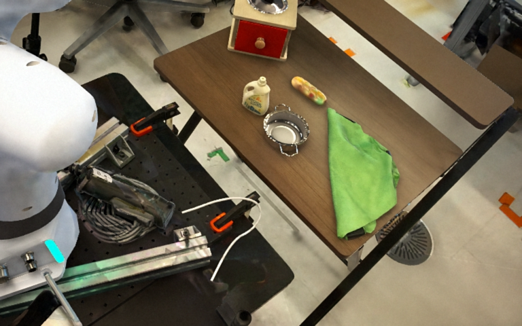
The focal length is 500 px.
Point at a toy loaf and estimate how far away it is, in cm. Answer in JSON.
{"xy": [304, 85], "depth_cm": 118.2}
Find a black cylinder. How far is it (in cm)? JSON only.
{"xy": [143, 198], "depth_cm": 87.4}
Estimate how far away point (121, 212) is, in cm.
87.5
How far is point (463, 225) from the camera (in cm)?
195.3
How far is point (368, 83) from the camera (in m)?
1.264
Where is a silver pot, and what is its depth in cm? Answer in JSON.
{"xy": [285, 129], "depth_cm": 111.8}
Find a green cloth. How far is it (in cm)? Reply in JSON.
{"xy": [358, 171], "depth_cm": 108.3}
